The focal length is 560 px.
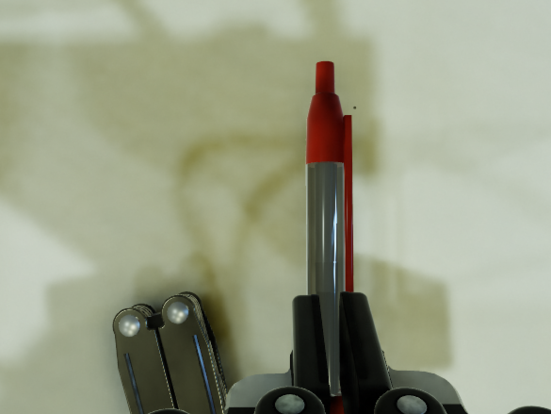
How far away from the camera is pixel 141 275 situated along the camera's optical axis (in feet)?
0.63

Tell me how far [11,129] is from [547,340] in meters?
0.20

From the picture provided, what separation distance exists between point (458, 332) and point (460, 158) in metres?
0.06

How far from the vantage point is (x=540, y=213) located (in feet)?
0.62

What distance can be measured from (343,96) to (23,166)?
0.371 ft

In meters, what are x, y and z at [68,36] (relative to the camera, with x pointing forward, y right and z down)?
(0.198, -0.072, -0.059)

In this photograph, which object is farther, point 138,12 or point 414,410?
point 138,12

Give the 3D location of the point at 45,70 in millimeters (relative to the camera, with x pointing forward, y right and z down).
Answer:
(197, -80, -47)

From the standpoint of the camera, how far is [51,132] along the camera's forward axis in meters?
0.20

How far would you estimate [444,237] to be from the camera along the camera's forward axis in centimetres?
19.0

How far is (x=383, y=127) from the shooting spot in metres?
0.19

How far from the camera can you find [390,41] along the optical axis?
0.20 m

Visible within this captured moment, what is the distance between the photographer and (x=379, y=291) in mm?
189

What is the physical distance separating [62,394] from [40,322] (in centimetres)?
2.6

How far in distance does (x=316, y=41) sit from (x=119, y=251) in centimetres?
9.9

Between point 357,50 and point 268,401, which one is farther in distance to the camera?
point 357,50

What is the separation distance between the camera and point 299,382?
4.06 inches

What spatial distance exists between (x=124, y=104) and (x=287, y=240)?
7.3 centimetres

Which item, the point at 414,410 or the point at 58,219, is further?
the point at 58,219

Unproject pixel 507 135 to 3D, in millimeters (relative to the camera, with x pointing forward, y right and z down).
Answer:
(192, 79, -24)

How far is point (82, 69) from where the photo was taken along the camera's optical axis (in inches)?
7.76
